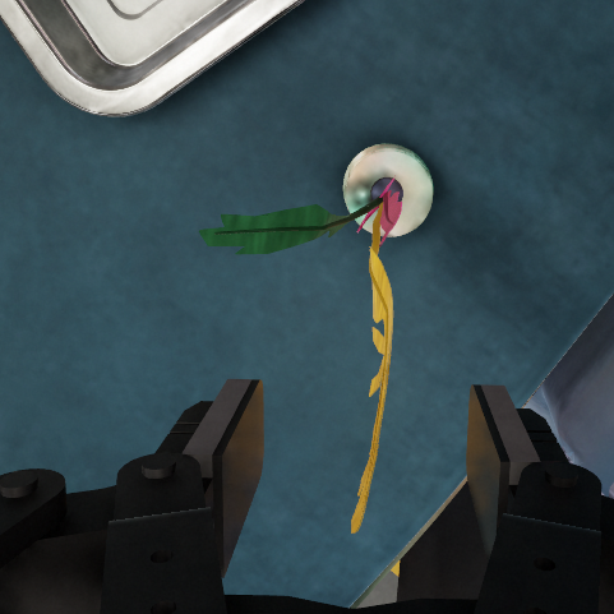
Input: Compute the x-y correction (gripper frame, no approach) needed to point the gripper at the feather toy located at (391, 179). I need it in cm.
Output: 0.7 to the right / 3.7 up
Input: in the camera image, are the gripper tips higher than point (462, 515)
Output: yes
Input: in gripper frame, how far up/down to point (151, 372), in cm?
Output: 5.9 down
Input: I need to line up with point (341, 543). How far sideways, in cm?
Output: 1.7 to the left
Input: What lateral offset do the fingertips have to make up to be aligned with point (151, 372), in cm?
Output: 10.8 to the left
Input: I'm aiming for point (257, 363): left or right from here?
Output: left
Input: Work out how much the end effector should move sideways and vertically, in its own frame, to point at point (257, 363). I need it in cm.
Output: 5.6 to the left / 5.3 down
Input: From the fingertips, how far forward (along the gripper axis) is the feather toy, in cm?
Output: 16.7
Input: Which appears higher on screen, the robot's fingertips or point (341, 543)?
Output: the robot's fingertips
